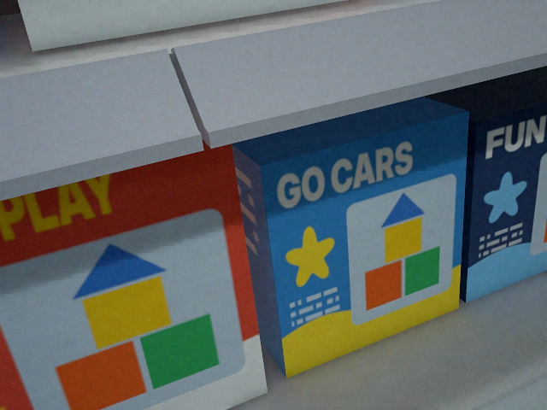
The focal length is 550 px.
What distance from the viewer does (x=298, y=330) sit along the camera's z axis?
1.625ft

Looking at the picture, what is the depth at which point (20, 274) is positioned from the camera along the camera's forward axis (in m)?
0.365

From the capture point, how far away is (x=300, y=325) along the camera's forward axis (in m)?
0.494

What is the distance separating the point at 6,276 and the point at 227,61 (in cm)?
22.6

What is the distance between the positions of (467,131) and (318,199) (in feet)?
0.509

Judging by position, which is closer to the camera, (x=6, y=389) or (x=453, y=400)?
(x=6, y=389)

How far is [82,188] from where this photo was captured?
0.361 meters

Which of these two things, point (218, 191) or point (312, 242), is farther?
point (312, 242)

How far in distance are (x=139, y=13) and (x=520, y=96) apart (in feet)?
1.346

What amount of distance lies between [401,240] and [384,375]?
12.5cm

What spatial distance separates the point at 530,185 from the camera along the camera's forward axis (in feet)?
1.828

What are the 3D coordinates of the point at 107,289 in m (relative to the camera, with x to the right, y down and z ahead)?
(-0.120, 0.061, 0.395)

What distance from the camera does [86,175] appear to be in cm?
20.8

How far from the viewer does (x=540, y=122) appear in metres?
0.530

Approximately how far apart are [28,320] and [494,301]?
0.453m

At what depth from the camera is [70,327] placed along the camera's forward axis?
39.4cm

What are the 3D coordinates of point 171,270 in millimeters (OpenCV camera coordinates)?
(-77, 49, 411)

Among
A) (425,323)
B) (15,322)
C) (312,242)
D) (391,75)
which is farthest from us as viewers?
(425,323)

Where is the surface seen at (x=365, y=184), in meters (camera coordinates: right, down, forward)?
(0.078, -0.018, 0.466)

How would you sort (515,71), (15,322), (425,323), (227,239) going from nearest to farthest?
1. (515,71)
2. (15,322)
3. (227,239)
4. (425,323)

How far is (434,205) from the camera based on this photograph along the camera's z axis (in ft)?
1.666

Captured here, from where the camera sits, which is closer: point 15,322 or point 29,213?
point 29,213

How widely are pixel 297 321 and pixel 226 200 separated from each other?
5.82 inches
